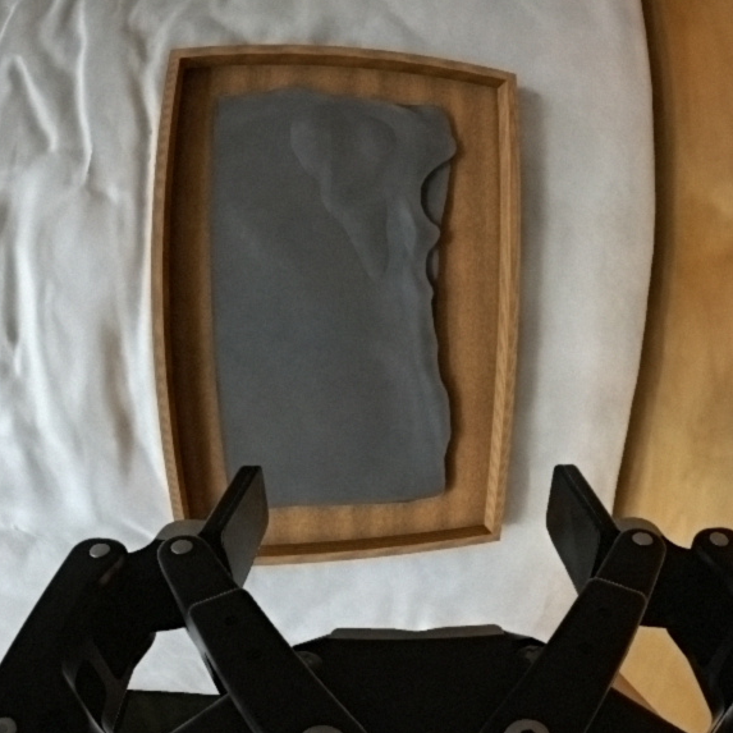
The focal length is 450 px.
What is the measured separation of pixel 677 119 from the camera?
0.357 meters

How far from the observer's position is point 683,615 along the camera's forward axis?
7.2 cm

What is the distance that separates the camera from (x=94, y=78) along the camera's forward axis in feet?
0.829

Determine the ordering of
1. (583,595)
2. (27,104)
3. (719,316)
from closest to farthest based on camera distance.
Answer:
(583,595)
(27,104)
(719,316)

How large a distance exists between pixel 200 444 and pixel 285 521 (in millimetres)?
86

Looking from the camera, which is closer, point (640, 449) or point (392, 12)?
point (392, 12)

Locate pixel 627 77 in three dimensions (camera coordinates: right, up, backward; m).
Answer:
(0.244, 0.284, -0.323)

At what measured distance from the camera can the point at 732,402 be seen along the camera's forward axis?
30.6 centimetres

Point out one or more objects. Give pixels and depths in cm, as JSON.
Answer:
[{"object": "wooden tray wall", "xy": [418, 63], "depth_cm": 27.0}]

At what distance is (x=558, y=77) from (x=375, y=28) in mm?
160

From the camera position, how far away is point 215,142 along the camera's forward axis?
0.270m

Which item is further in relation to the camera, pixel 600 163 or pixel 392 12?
pixel 600 163

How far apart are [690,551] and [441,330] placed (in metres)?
0.252

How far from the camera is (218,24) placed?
26.6 centimetres

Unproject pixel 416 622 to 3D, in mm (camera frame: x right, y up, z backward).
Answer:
(43, -233, -365)

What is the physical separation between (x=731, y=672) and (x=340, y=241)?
0.294 m

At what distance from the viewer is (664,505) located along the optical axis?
374 millimetres

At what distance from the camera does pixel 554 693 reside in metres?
0.044
